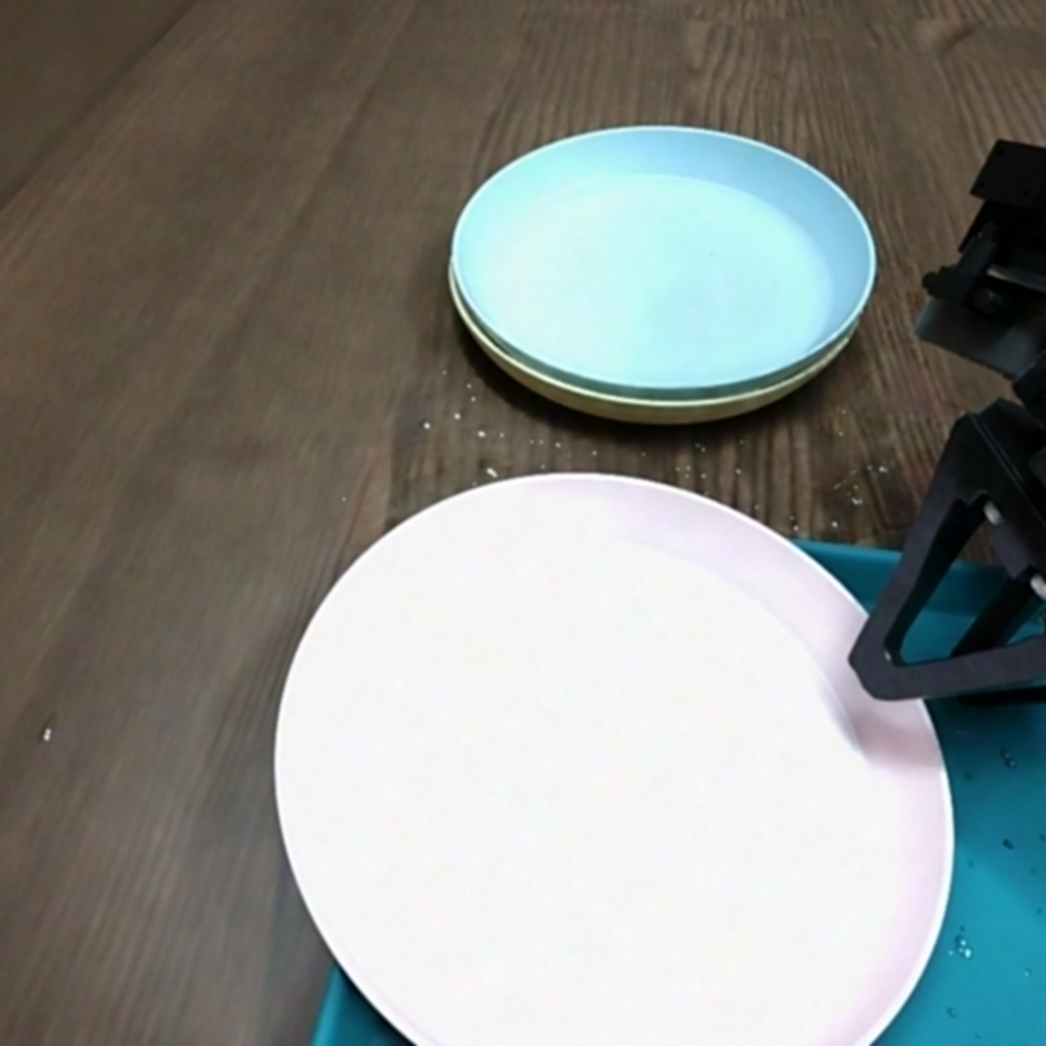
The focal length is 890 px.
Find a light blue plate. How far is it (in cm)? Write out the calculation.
Position in the image: (730, 258)
Edge pixels: (453, 264), (874, 264)
Size in pixels = 874 - 453 = 421 px
Actual size ≈ 18.4 cm
Depth = focal length * actual size / size in pixels = 890 * 18.4 / 421 = 38.9 cm
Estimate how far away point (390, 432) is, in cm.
37.0
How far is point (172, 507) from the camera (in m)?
0.345
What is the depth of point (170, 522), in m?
0.340
